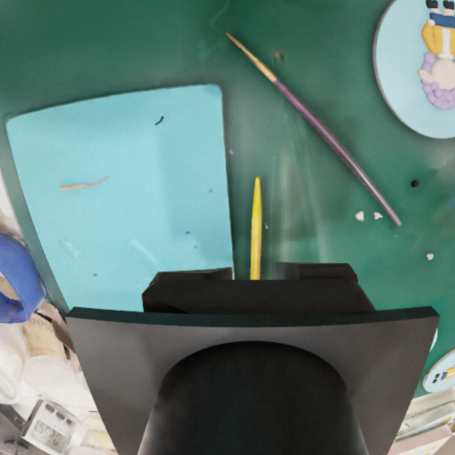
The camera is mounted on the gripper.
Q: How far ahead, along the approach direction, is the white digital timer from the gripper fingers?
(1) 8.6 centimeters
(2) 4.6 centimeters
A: (2)
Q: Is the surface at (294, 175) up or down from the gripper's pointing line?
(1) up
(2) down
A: (1)
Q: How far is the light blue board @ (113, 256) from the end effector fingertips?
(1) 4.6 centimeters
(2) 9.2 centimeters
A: (2)
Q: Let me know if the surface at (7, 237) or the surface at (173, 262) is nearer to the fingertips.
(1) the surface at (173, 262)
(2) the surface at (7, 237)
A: (1)
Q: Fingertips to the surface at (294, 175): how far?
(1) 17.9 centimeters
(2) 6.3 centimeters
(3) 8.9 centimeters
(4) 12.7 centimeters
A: (2)
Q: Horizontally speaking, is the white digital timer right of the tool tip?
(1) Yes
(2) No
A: (2)
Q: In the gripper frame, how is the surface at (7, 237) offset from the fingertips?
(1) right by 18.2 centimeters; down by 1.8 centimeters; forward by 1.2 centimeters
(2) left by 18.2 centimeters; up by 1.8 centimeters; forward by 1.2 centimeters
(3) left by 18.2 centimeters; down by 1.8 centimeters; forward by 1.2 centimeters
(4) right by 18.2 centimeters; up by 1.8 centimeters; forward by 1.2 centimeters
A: (2)
